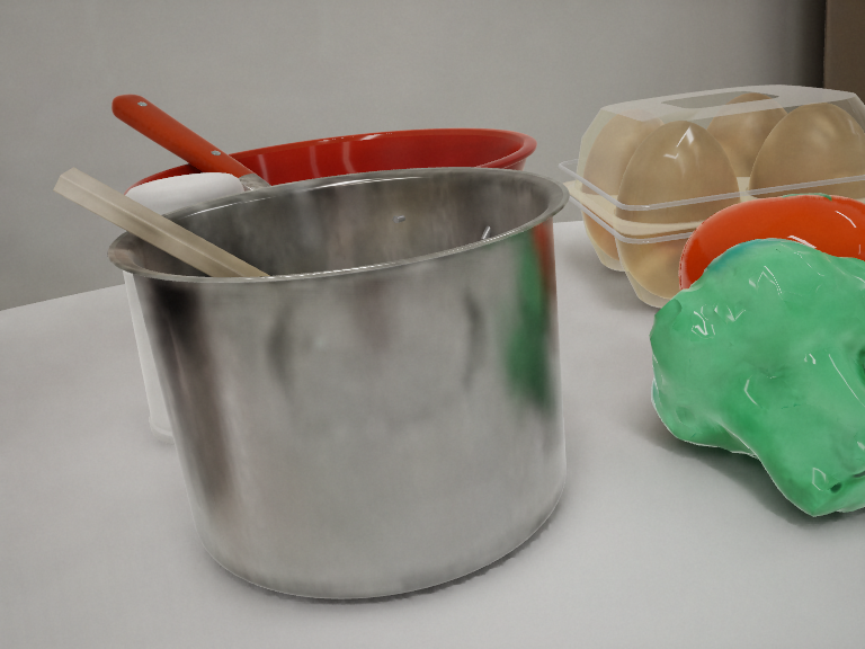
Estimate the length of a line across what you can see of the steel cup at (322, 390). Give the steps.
Actual span: about 7.9 cm
Edge pixels: (166, 413), (560, 357)
Span in the image = sqrt((560 - 166)^2 + (413 - 357)^2) = 398 px
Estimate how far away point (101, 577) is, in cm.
17.7
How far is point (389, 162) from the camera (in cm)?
39.7
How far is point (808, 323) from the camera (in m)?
0.167
